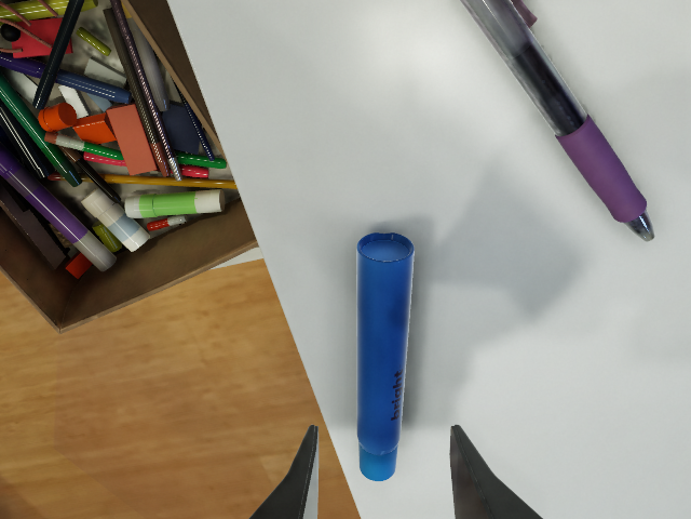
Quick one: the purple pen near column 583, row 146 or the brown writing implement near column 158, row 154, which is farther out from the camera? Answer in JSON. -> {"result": "brown writing implement"}
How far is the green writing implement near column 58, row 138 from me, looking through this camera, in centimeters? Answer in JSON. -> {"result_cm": 47.4}
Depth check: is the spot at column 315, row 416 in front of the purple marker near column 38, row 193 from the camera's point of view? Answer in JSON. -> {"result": false}
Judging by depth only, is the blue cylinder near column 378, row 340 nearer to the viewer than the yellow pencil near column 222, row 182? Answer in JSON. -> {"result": true}
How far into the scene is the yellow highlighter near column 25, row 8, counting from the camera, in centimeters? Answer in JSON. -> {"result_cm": 43.3}
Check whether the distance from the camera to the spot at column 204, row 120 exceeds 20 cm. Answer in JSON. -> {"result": true}
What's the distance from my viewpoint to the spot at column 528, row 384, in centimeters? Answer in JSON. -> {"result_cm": 27.1}
